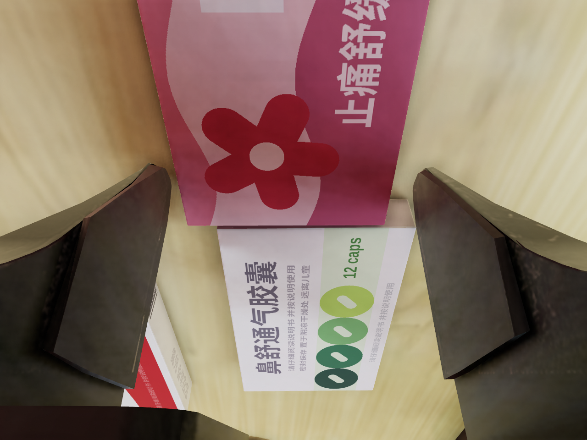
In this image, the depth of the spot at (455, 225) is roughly 11.1 centimeters.
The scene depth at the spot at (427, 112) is 14.6 centimeters.
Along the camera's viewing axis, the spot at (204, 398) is 28.9 centimeters out.
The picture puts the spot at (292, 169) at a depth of 13.7 centimeters.
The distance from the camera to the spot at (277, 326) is 20.3 centimeters.
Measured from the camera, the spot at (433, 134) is 15.2 centimeters away.
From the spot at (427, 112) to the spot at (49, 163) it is 13.3 centimeters.
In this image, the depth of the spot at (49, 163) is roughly 15.9 centimeters.
